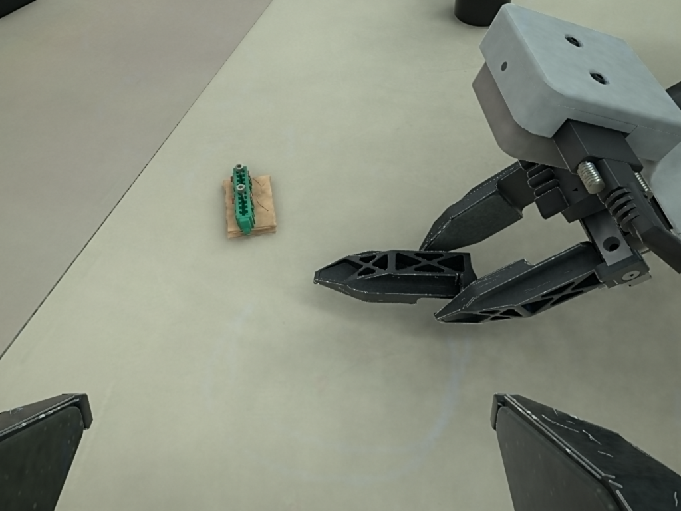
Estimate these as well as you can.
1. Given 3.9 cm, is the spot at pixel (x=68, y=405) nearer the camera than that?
No
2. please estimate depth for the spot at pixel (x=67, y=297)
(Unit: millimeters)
305 mm
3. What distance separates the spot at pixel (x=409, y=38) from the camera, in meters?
0.450 m
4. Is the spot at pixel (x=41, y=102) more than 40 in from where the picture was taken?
No
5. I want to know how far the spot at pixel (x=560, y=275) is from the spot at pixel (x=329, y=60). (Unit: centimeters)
30.5 cm
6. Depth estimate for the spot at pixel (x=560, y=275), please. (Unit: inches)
8.1 in
